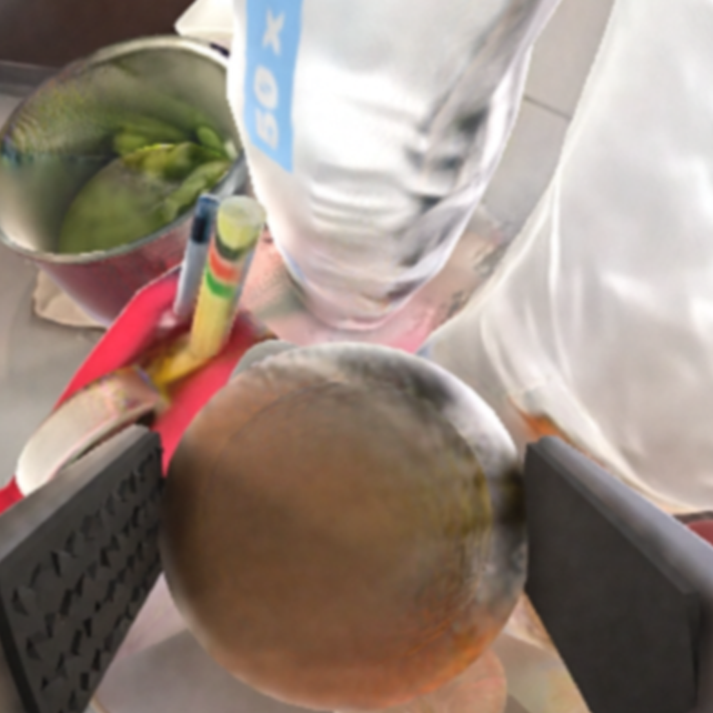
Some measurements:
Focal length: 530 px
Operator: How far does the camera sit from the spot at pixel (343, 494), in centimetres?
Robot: roughly 8.2 cm
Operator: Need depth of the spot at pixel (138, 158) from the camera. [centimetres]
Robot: roughly 32.4 cm
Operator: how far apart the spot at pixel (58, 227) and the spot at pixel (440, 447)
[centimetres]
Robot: roughly 32.0 cm
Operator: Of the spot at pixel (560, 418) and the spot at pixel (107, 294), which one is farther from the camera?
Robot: the spot at pixel (107, 294)
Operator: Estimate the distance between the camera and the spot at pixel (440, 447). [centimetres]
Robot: roughly 8.6 cm
